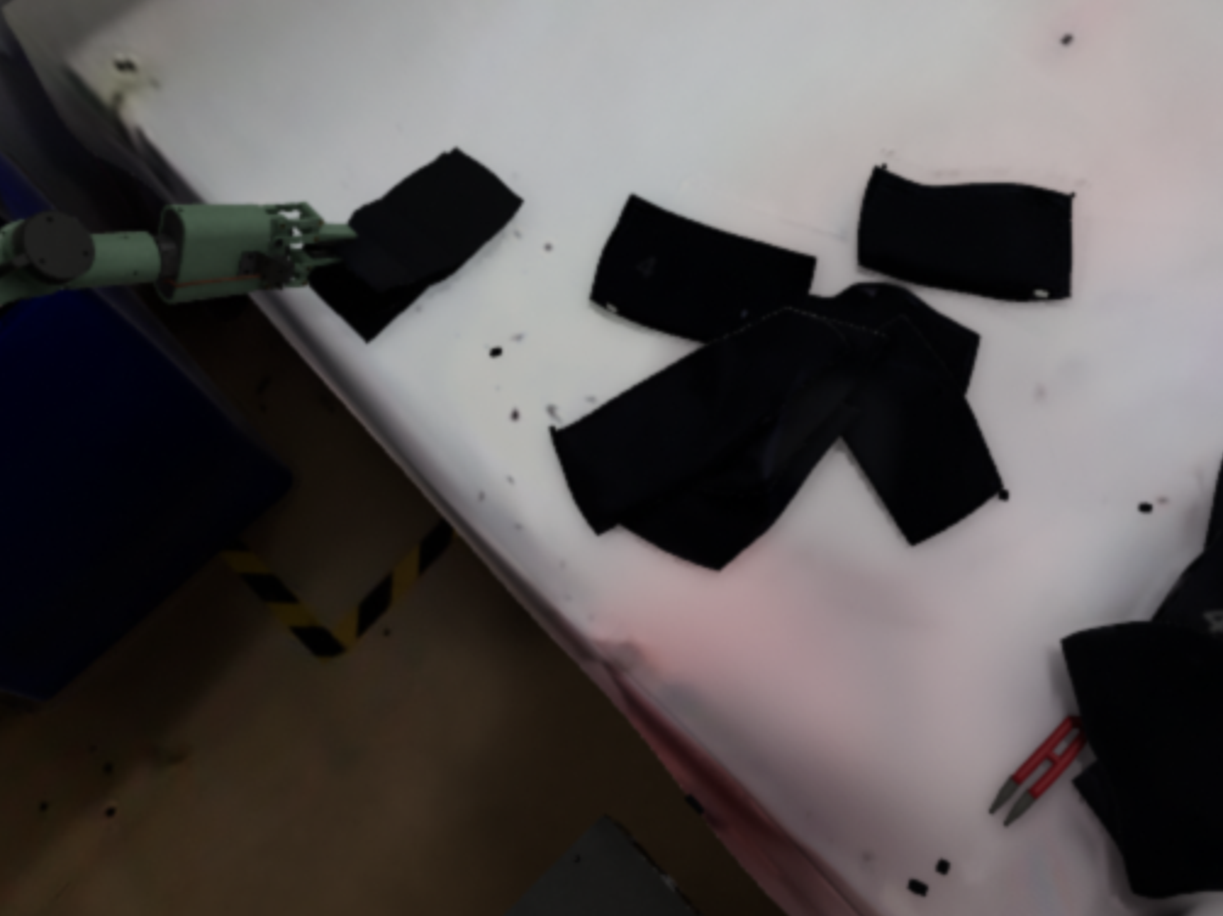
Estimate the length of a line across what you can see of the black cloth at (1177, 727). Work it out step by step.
True span ~ 21.9 cm
Opposite edges: (1149, 621), (1222, 891)
Span in the image = sqrt((1222 - 1149)**2 + (891 - 621)**2) = 280 px
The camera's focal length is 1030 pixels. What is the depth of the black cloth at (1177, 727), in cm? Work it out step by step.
Distance = focal length * true span / span in the image = 1030 * 21.9 / 280 = 80.6 cm
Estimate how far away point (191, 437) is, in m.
1.567
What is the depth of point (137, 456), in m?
1.511
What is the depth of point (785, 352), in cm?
105.6
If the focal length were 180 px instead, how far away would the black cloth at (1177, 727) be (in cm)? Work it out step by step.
Distance = focal length * true span / span in the image = 180 * 21.9 / 280 = 14.1 cm
